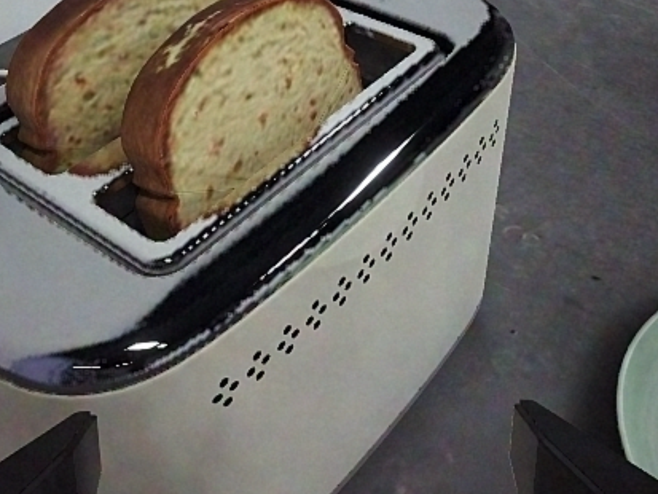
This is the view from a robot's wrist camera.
How much up or down, in tool terms, separates the jaws' aim from point (129,480)? Write numbers in words.
down eighty-two millimetres
What lateral offset separates point (528,247) from the gripper's fingertips? Write numbers in words.
right one hundred thirty-six millimetres
How far apart are the jaw tips and point (552,223)? Write numbers in words.
three hundred ninety-eight millimetres
How much reach is still needed along the approach axis to get level with point (129,480)? Write numbers in words.
ninety-nine millimetres
remaining end effector advance to point (528,247)? Write numbers in words.
three hundred thirty-seven millimetres
